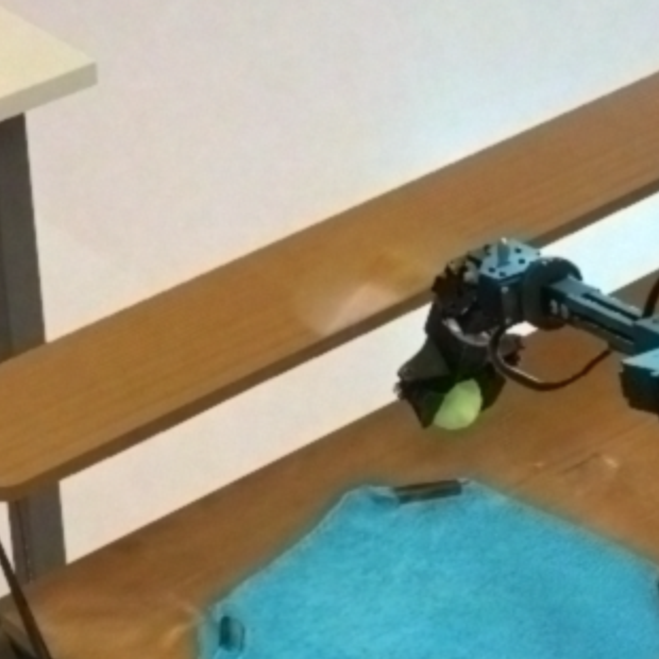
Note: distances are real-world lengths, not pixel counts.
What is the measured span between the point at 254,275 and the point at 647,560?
0.36 metres

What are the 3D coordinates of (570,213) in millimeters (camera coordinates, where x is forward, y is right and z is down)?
(2046, 188, -90)

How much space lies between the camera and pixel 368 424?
203.0cm

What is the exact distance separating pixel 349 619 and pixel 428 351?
199mm

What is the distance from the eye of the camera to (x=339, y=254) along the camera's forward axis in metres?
2.00

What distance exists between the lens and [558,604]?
6.020 feet

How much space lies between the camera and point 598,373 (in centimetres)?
208.3

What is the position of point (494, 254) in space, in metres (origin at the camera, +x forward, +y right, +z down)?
(1.767, 0.111, -0.051)

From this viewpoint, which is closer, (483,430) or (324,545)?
(324,545)

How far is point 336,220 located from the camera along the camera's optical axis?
2047mm

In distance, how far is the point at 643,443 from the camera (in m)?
2.00

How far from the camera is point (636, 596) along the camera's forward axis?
1.84m

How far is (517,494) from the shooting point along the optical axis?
1.95 meters

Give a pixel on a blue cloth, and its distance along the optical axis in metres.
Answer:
(351, 636), 1.811 metres

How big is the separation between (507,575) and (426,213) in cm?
32.8

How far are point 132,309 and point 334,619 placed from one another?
0.942 feet

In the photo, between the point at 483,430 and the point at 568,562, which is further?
the point at 483,430
